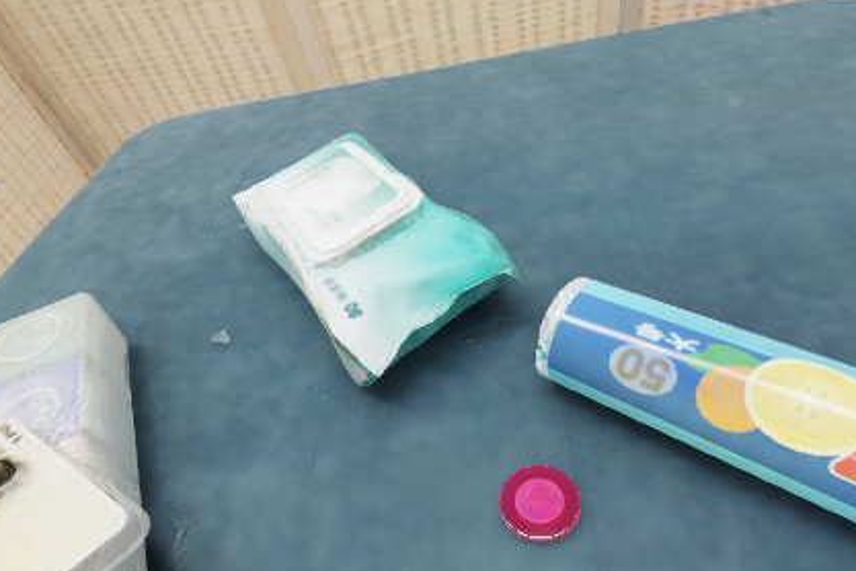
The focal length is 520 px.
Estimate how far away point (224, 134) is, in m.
0.50
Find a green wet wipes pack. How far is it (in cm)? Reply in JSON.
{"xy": [325, 220], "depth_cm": 26.0}
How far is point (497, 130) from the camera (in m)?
0.40
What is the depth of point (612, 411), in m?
0.22
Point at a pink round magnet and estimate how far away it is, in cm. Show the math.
Pixel: (557, 508)
Endpoints: (511, 475), (568, 532)
Size in pixels = sqrt((568 - 511)^2 + (532 - 475)^2) = 81 px
Real size ≈ 3.0 cm
Depth = focal length * real size / size in pixels = 520 * 3.0 / 81 = 19.3 cm
